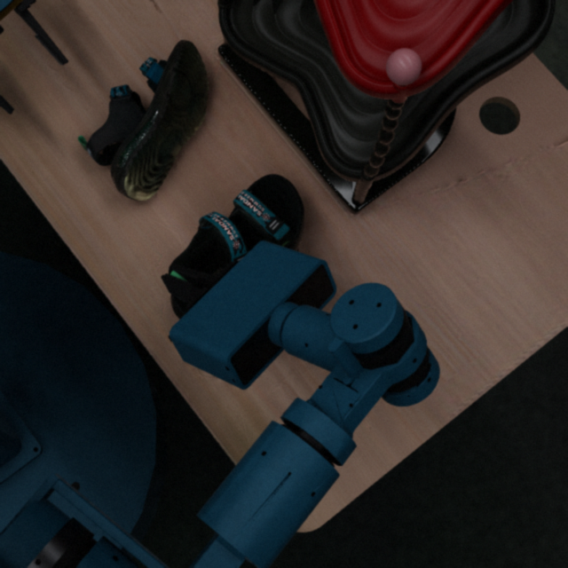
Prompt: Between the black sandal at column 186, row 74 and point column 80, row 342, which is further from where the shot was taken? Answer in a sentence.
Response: Point column 80, row 342, it's more distant.

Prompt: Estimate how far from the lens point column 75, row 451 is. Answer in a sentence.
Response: The camera is 140.8 centimeters from point column 75, row 451.

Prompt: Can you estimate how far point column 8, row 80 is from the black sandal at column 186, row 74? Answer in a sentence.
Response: That's roughly 22.8 centimeters.

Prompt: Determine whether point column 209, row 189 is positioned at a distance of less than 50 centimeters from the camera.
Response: No

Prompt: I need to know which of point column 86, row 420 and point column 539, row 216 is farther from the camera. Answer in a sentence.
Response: That would be point column 86, row 420.

